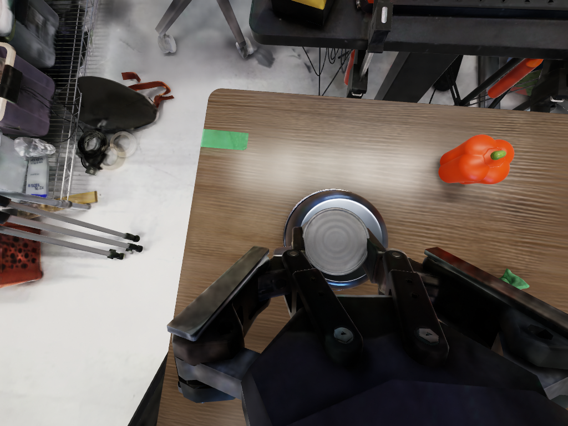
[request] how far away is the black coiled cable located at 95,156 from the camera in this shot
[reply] 41.4 inches
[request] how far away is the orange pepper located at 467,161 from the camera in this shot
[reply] 8.7 inches
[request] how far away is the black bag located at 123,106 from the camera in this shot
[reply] 38.8 inches
